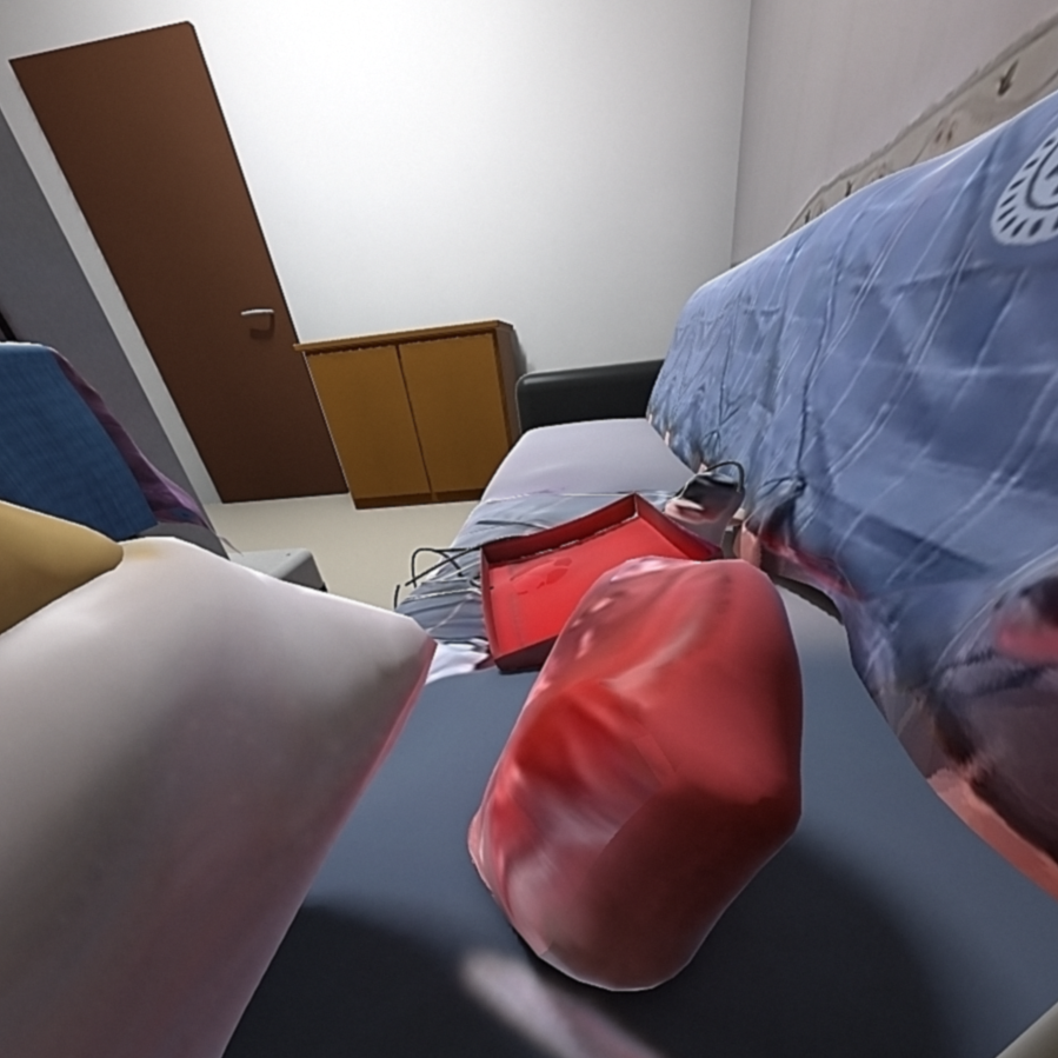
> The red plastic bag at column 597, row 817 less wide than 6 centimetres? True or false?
False
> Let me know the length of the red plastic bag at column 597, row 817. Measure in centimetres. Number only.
15.4
